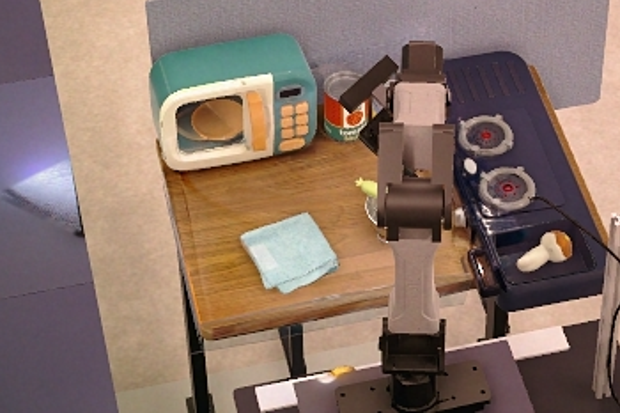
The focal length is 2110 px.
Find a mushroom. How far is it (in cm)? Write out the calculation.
Location: (535, 257)
Opposite edges: (521, 257), (570, 241)
Apparent span = √((570 - 521)² + (257 - 241)²) = 52 px
Physical span ≈ 7.2 cm
Distance from the camera = focal length · physical span / apparent span = 2110 · 7.2 / 52 = 292.2 cm
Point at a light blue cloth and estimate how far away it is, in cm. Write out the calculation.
Location: (280, 264)
Opposite edges: (258, 267), (323, 235)
Apparent span = √((323 - 258)² + (267 - 235)²) = 72 px
Physical span ≈ 10.6 cm
Distance from the camera = focal length · physical span / apparent span = 2110 · 10.6 / 72 = 310.6 cm
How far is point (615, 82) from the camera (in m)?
4.245
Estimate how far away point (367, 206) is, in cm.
303.2
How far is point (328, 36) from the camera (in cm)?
314.7
